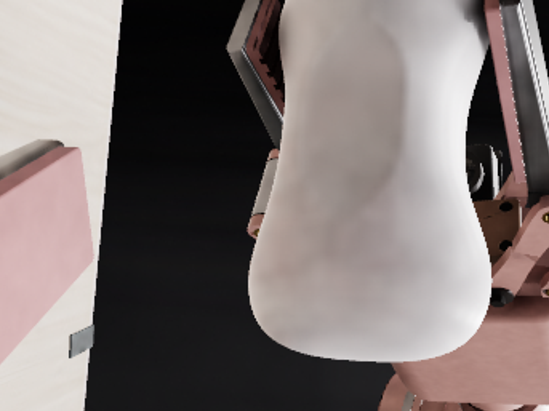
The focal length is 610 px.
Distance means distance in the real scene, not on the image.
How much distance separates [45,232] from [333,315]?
0.165ft

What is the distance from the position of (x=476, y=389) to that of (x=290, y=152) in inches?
6.92

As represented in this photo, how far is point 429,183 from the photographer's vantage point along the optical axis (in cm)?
11.0

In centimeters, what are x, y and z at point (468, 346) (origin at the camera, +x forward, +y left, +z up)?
(21.8, -7.3, -5.2)

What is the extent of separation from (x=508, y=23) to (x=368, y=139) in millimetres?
37

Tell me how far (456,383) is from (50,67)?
37.4 centimetres

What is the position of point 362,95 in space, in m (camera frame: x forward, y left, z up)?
(0.118, -0.018, 0.022)

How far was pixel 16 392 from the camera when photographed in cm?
46.8

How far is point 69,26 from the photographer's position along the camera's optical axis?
499mm

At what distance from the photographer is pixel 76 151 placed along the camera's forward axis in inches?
3.81

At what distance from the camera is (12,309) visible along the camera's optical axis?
0.08m

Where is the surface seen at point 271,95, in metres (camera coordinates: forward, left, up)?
(0.150, 0.000, 0.027)

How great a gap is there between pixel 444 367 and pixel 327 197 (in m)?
0.15

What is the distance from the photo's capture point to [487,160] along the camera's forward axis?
0.22m

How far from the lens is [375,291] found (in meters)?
0.11

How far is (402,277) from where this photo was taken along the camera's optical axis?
106mm

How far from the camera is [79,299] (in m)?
0.55

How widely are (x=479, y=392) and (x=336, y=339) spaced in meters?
0.17
